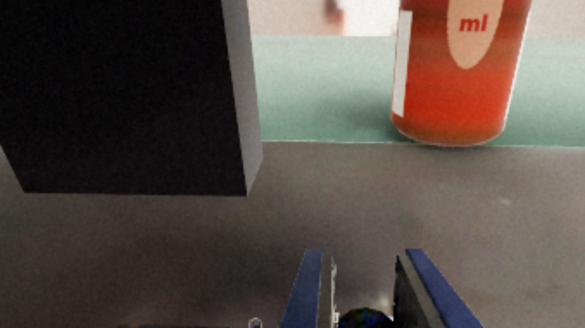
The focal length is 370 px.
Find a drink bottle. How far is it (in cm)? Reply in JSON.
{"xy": [458, 21], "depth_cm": 18.4}
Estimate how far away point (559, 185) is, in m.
0.185
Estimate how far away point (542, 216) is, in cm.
16.3
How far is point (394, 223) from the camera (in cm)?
15.9
